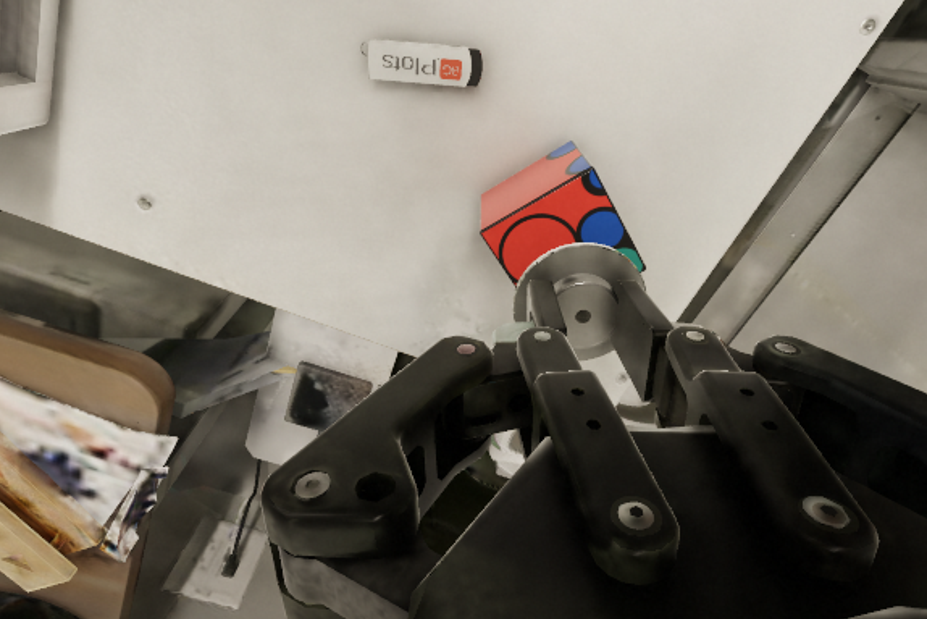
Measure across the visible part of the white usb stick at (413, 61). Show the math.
Actual size: about 5.4 cm
Edge pixels: (368, 58), (482, 68)
Size in pixels = sqrt((482 - 368)^2 + (68 - 58)^2) = 114 px
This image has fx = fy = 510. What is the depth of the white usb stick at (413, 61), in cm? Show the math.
Distance = focal length * actual size / size in pixels = 510 * 5.4 / 114 = 24.2 cm
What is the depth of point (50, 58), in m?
0.245
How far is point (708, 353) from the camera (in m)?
0.114
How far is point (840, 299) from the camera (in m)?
0.998
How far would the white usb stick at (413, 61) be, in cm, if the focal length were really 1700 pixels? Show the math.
Distance = focal length * actual size / size in pixels = 1700 * 5.4 / 114 = 80.5 cm
